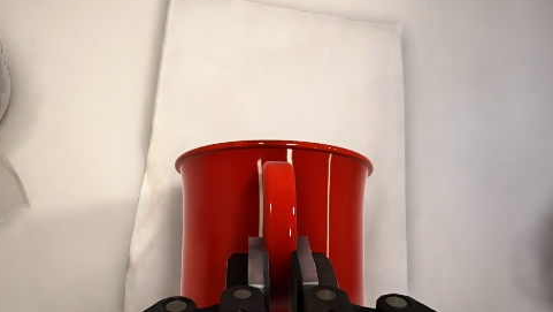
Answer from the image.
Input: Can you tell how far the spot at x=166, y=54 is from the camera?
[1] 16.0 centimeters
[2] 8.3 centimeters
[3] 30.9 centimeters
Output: 3
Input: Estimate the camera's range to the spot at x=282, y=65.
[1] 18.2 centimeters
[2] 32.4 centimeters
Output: 2
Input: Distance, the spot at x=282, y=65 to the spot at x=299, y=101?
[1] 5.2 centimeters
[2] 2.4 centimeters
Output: 2
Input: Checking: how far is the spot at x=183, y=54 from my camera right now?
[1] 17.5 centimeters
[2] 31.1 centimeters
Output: 2
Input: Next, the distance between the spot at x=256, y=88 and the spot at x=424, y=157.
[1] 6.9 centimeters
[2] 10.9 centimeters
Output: 2
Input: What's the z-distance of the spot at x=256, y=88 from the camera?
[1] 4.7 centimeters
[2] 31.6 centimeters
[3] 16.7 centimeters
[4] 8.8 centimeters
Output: 2
